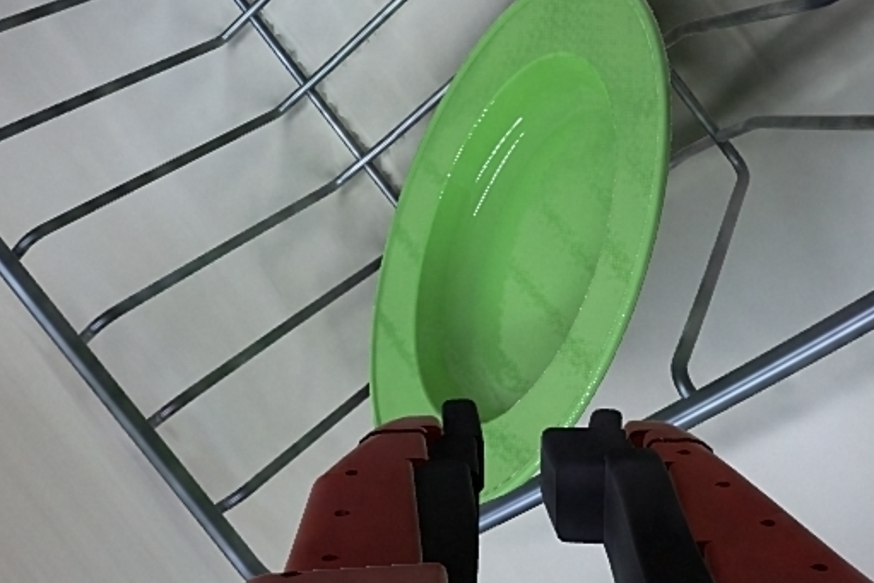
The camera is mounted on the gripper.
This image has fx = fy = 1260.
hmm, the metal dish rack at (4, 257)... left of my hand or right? left
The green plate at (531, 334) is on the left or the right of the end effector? right
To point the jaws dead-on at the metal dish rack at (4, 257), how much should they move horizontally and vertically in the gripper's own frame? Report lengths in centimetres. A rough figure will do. left: 11, down: 2
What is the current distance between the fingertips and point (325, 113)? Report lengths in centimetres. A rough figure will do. 19
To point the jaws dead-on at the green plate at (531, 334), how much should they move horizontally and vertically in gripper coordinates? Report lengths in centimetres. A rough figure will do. right: 1, down: 3
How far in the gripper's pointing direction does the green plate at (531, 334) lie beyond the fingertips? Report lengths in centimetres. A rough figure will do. 11
